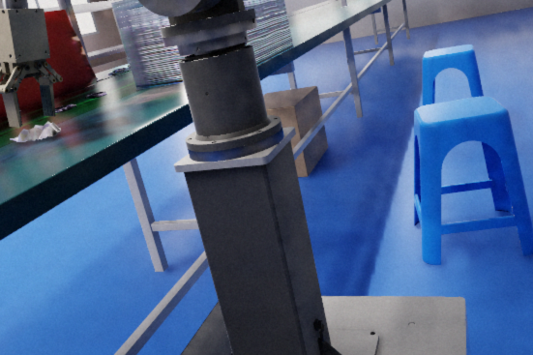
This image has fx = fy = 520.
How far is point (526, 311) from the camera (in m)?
1.361
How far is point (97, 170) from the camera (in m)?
0.683
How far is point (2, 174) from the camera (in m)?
0.675
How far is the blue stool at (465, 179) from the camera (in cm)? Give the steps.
True size: about 42.7 cm
Opposite edges: (453, 100), (474, 231)
Size in pixels = sqrt((474 - 453)^2 + (231 - 100)^2) = 133 px
Depth = focal length * true size / size in pixels = 520 * 42.7 / 133 = 166.9 cm
